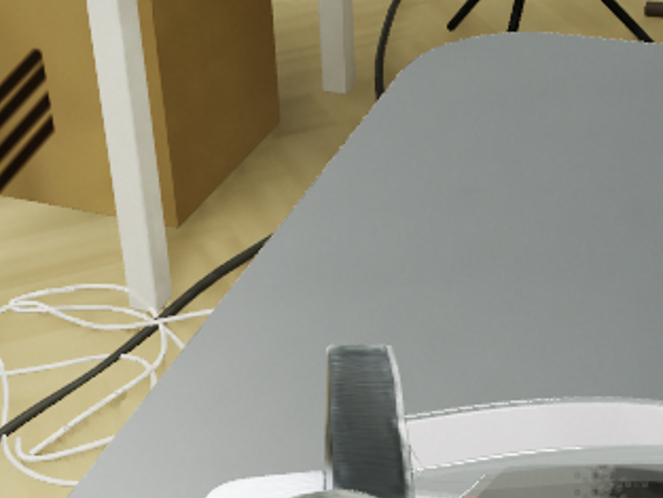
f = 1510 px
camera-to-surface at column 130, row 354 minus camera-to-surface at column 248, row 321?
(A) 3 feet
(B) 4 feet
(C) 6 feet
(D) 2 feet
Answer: B
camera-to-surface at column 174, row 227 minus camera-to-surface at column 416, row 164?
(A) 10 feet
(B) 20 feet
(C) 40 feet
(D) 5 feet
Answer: D
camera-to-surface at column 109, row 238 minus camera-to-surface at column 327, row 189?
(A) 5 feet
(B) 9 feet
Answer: A
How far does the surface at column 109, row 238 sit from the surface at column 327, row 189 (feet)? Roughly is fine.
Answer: 5 feet
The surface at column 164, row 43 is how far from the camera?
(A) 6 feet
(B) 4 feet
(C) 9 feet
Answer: A
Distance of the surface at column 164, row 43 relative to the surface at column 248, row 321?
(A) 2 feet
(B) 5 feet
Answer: B
